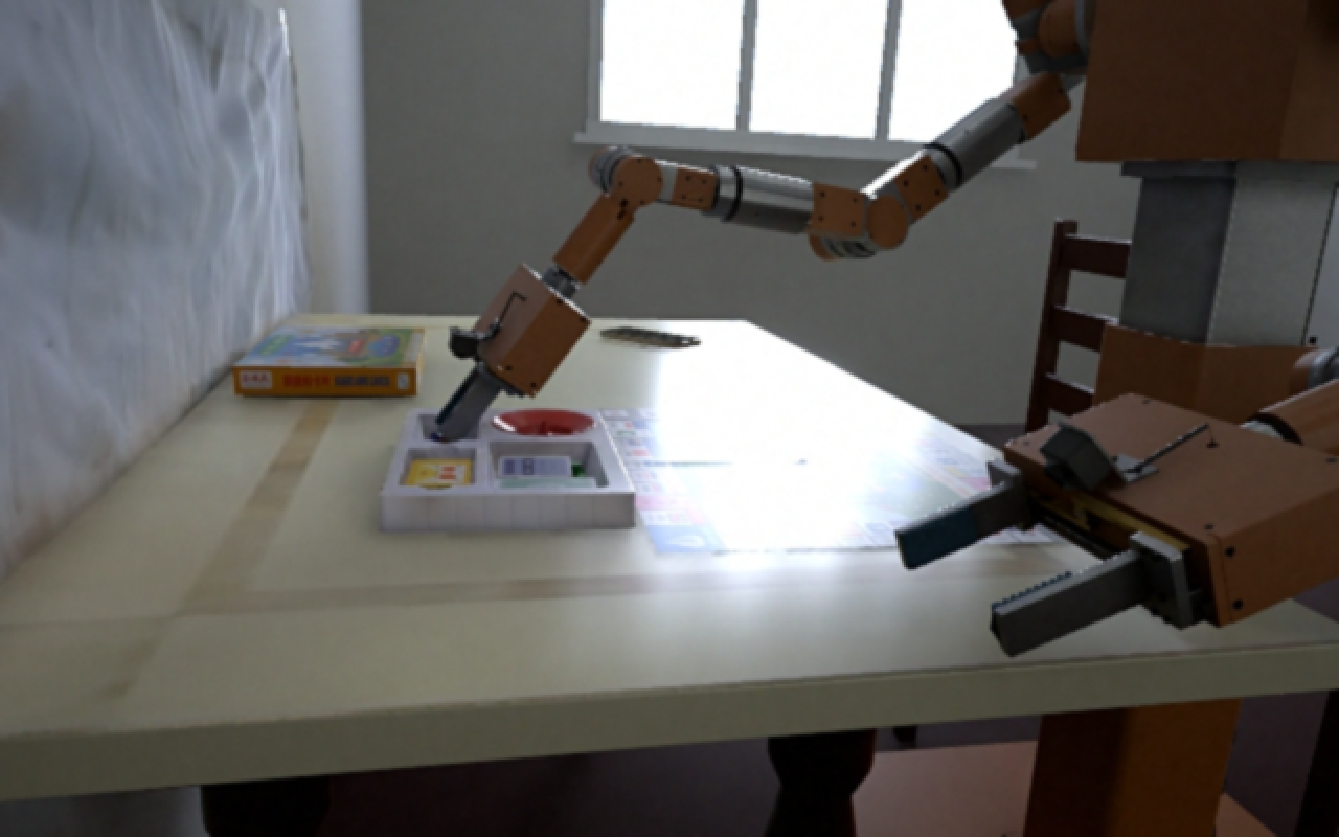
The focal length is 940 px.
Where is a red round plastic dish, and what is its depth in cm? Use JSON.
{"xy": [536, 419], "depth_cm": 96.1}
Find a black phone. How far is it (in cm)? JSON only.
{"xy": [651, 337], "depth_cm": 157.1}
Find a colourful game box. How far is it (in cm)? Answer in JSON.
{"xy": [375, 354], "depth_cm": 116.9}
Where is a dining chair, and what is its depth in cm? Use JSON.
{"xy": [1114, 264], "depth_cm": 182.2}
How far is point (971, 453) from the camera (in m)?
1.008
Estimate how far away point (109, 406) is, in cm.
78.5
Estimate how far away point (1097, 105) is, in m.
0.960
